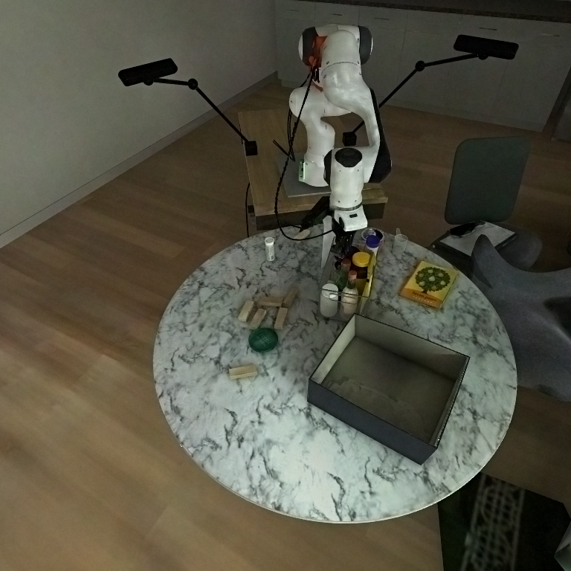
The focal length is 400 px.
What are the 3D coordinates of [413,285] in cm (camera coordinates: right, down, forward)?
(42.1, -0.1, 132.0)

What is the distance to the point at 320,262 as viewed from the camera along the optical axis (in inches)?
56.14

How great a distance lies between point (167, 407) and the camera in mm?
1045

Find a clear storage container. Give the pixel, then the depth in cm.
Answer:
(337, 311), 120.5 cm

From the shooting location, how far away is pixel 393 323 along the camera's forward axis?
1.219 metres

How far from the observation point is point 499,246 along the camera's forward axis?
1.880 meters

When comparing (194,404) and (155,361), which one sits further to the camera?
(155,361)

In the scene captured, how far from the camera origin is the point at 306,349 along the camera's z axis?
116.2 centimetres

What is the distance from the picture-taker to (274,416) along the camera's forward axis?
1018mm

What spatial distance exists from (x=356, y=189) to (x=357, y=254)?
0.232 m

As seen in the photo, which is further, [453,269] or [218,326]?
[453,269]

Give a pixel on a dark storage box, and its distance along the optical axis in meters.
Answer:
(372, 377), 1.088 meters

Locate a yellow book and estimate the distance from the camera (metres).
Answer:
(436,284), 1.314 metres

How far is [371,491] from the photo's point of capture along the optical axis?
88.8cm

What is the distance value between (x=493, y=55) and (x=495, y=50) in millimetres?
21

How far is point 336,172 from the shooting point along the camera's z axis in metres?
1.007

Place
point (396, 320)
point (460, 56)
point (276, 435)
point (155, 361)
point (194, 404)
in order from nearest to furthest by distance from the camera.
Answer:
point (276, 435), point (194, 404), point (155, 361), point (396, 320), point (460, 56)

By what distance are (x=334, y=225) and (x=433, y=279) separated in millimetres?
434

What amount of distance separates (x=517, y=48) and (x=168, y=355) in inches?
52.31

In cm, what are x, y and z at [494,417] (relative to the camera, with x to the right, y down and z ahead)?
(52.2, 33.0, 100.0)

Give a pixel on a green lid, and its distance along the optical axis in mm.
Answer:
[266, 340], 1183 mm
